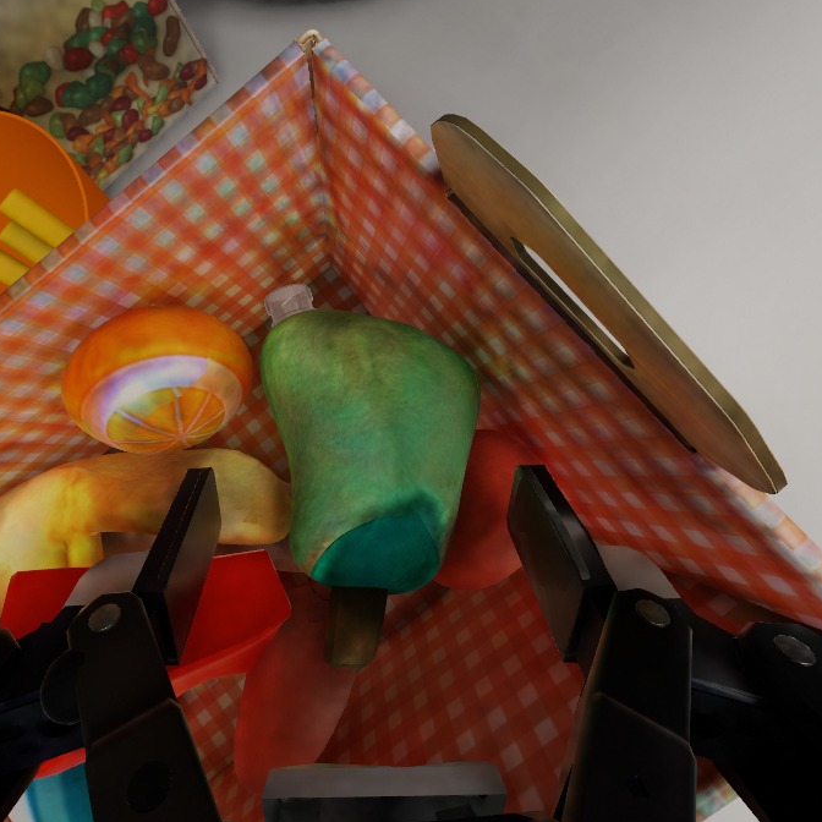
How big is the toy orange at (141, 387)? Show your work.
Physical size ≈ 5.3 cm
Endpoints: (73, 421), (240, 338)
Size in pixels = √((240 - 73)² + (421 - 338)²) = 186 px
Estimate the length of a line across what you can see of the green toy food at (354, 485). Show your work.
Physical size ≈ 4.7 cm
Endpoints: (292, 496), (466, 466)
Size in pixels = √((466 - 292)² + (496 - 466)²) = 177 px
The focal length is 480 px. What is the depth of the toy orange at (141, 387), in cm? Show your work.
Depth = focal length · physical size / size in pixels = 480 · 5.3 / 186 = 13.7 cm
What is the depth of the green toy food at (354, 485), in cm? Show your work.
Depth = focal length · physical size / size in pixels = 480 · 4.7 / 177 = 12.7 cm
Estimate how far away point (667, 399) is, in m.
0.083
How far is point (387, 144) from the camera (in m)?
0.111
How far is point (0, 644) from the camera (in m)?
0.075
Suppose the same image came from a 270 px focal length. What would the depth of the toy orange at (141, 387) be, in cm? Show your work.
Depth = focal length · physical size / size in pixels = 270 · 5.3 / 186 = 7.7 cm
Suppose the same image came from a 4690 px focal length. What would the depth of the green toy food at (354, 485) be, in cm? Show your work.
Depth = focal length · physical size / size in pixels = 4690 · 4.7 / 177 = 124.5 cm
